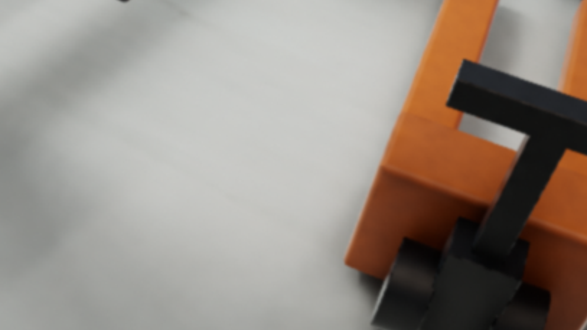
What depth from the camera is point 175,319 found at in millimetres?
237

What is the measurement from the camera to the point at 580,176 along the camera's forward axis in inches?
9.45

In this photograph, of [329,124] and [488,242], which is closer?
[488,242]

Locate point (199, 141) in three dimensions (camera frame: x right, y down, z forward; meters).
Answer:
(-0.025, -0.006, 0.279)

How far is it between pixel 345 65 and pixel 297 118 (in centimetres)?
3.0

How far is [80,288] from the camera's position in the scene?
237mm

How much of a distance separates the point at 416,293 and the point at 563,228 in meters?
0.034

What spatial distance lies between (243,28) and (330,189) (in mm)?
67

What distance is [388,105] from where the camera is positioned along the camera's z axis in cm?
30.5

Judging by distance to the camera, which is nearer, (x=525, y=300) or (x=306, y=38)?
(x=525, y=300)

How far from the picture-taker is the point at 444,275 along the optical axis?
0.748 feet

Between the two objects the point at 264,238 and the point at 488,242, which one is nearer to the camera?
the point at 488,242

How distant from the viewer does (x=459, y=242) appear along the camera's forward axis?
8.92 inches

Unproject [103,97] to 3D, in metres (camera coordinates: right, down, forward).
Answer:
(-0.052, -0.018, 0.284)

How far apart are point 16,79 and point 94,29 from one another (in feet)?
0.105

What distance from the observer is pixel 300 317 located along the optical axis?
0.245 m

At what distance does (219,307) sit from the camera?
242 mm

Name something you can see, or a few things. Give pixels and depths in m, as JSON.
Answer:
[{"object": "pallet jack", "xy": [522, 268], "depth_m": 0.225}]
